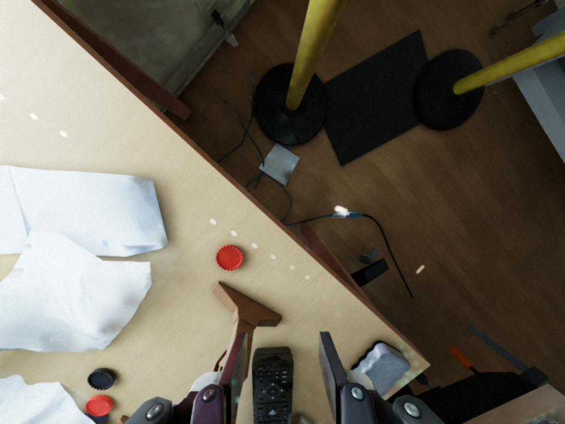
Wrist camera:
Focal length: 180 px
> Figure out whether the barrier post located at x=284, y=102 or the point at x=54, y=36 is nearer the camera.
the point at x=54, y=36
> Say which is more distant from the camera: the red disc located at x=226, y=255 or the mat located at x=353, y=99.
the mat
> I need the actual distance from the mat located at x=353, y=99 to the red disc located at x=226, y=255, not the on-screen one.
98.6 centimeters
> I want to know how far the point at x=54, y=36 is from the barrier post located at x=284, y=102.
74.9 centimeters
> Can you tell how far the point at x=75, y=297 is from the camera?
19.3 centimeters
> Report the depth value at the point at x=406, y=191.
100.0 centimeters
> How much distance separates the camera from the point at x=430, y=209?
103.4 centimeters
> Can you tell how much farther the camera is from the point at x=357, y=261 than from the point at x=508, y=386?
66.7 centimeters
